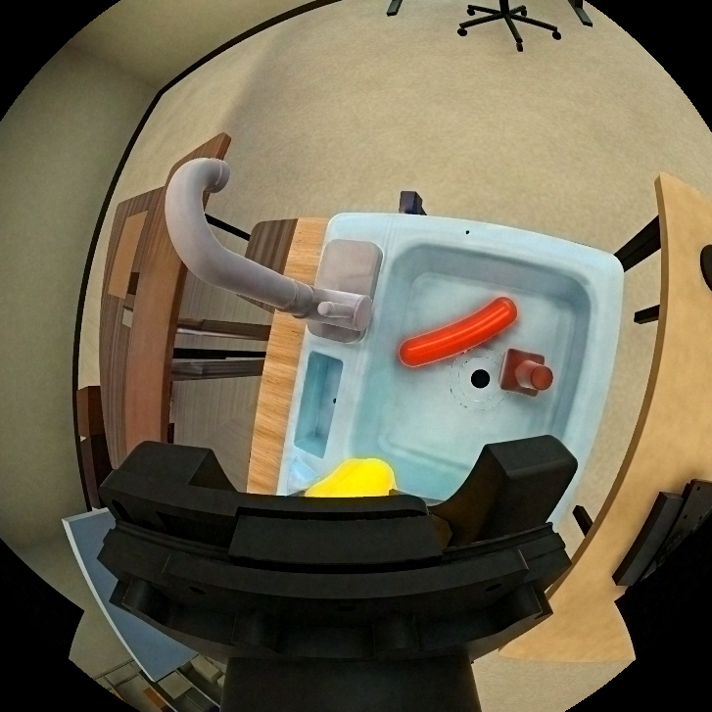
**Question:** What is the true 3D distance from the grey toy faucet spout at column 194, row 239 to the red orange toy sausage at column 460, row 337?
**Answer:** ~8.2in

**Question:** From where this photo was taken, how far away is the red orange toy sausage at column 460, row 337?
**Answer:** ~9.2in

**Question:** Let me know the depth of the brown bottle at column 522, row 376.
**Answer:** ~6.5in

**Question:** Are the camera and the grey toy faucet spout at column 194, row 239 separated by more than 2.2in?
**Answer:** yes

